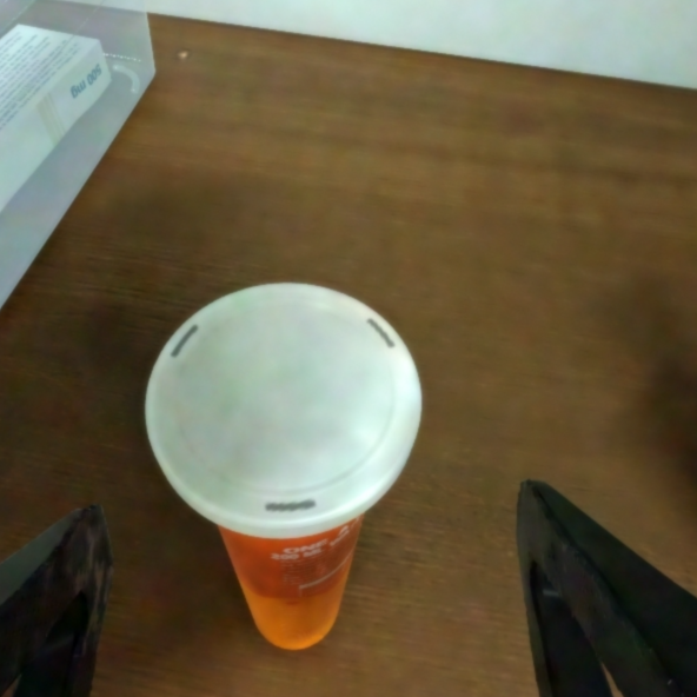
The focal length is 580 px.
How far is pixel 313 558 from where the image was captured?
0.09 meters

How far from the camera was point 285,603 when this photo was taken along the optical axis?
4.70 inches

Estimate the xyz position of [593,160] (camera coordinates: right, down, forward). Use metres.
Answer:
(0.139, -0.107, 0.321)

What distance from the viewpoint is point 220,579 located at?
19.0 centimetres

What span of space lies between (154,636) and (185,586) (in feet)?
0.05

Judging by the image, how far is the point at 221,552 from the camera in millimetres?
195

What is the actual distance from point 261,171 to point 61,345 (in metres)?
0.13

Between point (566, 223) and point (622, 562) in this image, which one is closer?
point (622, 562)

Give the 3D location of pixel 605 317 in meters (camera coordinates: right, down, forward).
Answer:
(0.116, -0.015, 0.259)

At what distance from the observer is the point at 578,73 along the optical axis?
370mm

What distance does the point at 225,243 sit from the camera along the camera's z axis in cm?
26.9

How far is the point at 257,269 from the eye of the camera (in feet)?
0.86

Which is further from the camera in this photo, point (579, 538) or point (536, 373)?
point (536, 373)

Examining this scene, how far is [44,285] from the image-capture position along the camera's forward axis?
248mm

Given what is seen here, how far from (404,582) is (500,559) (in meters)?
0.03

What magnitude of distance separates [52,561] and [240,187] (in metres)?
0.24

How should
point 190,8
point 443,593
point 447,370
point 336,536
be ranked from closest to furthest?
point 336,536 < point 443,593 < point 447,370 < point 190,8

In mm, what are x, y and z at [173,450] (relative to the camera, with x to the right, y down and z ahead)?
(-20, 12, 67)

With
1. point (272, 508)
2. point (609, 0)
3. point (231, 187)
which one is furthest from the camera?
point (609, 0)

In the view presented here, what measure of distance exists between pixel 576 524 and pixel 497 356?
168 millimetres

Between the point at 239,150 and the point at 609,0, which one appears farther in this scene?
the point at 609,0

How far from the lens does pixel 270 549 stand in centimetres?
8.6

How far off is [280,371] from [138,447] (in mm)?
157
